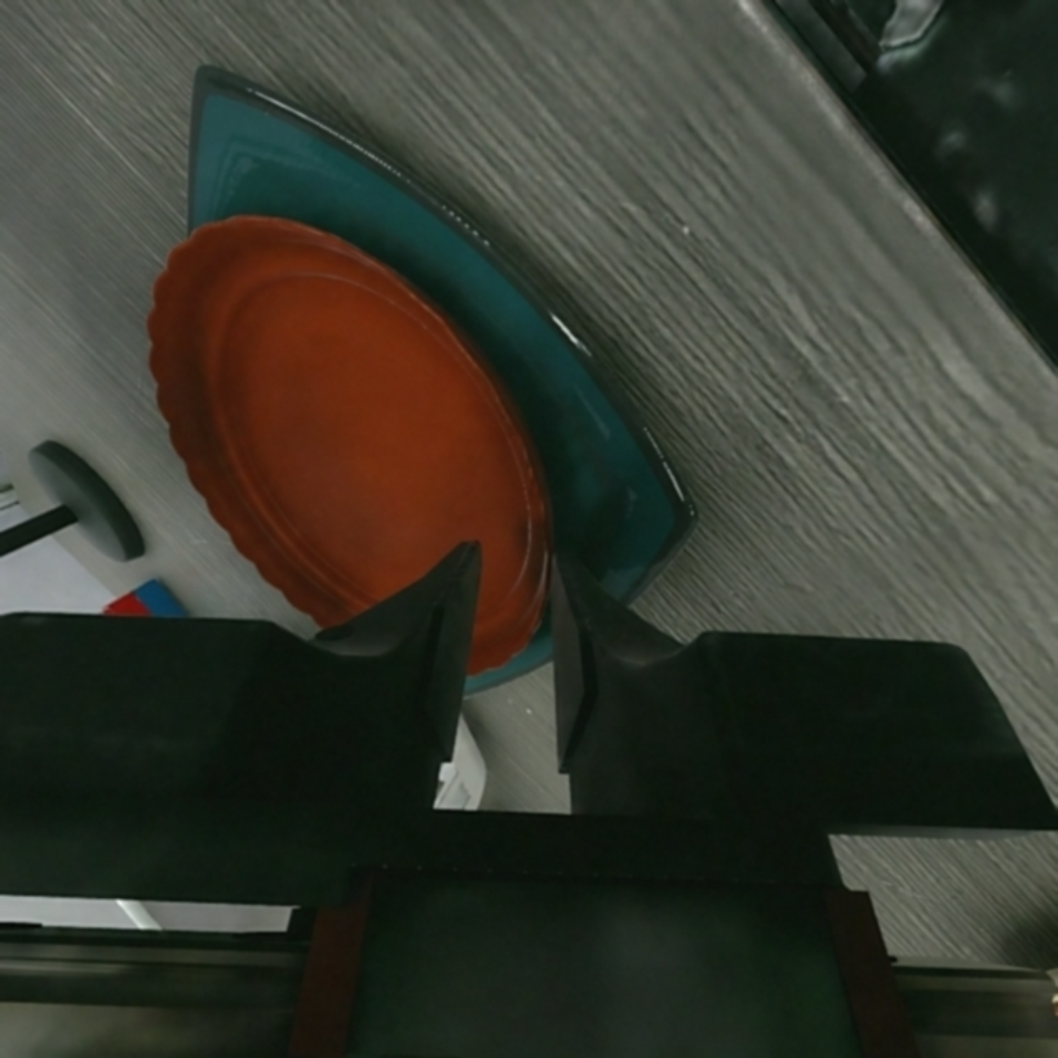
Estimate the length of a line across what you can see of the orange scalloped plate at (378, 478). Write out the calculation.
Real size ~ 16.8 cm
Edge pixels: (176, 246), (530, 639)
Apparent size = sqrt((530 - 176)**2 + (639 - 246)**2) = 529 px
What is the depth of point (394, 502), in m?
0.195
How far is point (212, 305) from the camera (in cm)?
17.0
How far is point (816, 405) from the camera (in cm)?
11.7
